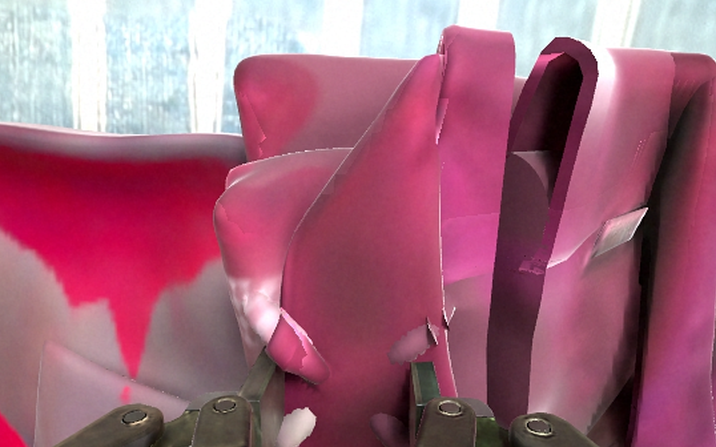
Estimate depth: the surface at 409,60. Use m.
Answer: 0.190
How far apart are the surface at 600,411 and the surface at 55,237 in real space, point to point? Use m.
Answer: 0.295
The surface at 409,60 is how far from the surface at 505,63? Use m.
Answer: 0.064
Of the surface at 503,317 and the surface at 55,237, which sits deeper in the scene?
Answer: surface at 55,237
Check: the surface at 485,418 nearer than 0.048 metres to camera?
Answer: No
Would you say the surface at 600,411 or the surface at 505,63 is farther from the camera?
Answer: surface at 600,411
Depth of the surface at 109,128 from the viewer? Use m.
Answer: 0.298
